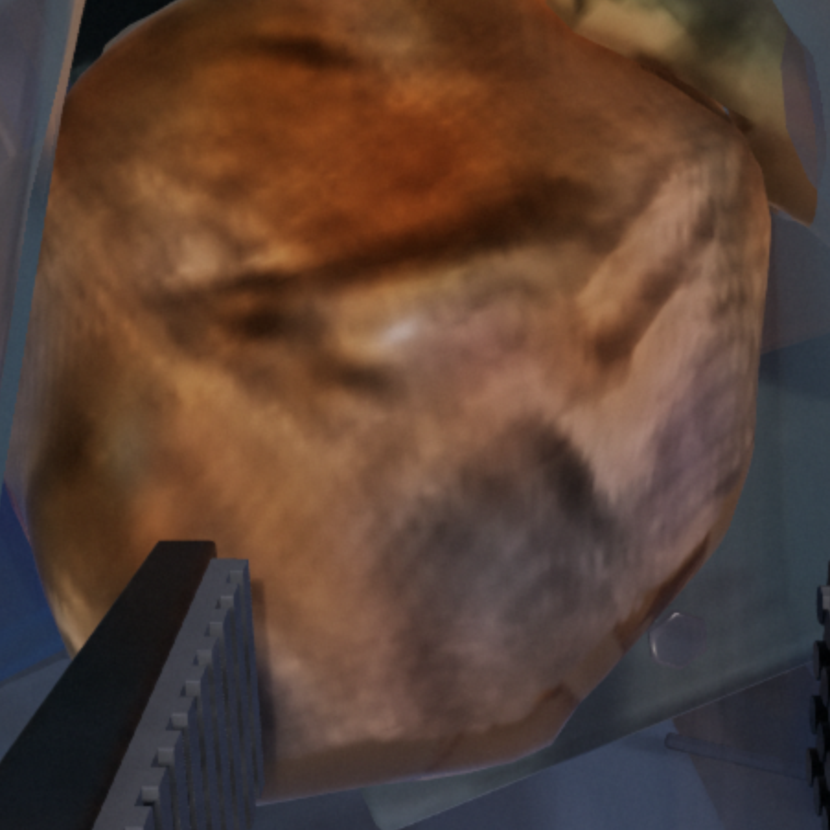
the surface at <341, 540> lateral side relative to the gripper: left
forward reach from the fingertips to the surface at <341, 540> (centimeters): 3
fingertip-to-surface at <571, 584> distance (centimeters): 4
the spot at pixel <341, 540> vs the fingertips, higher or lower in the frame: higher
